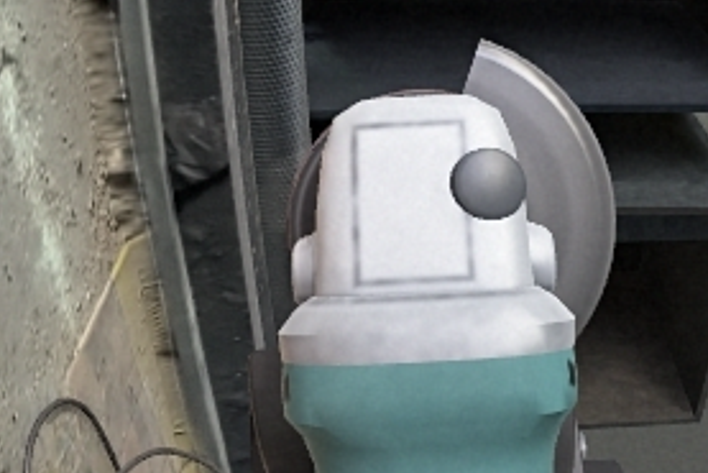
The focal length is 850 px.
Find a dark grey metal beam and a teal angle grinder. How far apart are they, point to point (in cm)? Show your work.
Dark grey metal beam: pixel (131, 24), depth ≈ 56.1 cm
Teal angle grinder: pixel (394, 338), depth ≈ 17.1 cm
Gap across the image ≈ 27.7 cm
Depth gap = 56.1 - 17.1 = 39.0 cm
Distance = √(gap across the image² + depth gap²) = √(27.7² + 39.0²) = 47.8 cm
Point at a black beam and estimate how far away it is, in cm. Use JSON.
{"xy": [190, 80], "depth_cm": 60.7}
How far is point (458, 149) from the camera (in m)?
0.193
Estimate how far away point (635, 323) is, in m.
1.780
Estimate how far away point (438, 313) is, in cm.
17.4
